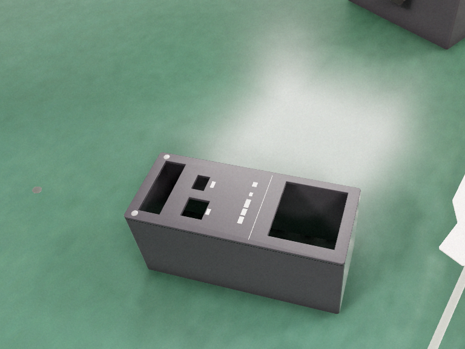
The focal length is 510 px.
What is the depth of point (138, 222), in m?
0.217
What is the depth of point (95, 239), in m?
0.264
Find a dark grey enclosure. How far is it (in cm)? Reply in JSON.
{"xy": [234, 228], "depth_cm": 21.1}
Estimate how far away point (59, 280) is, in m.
0.249
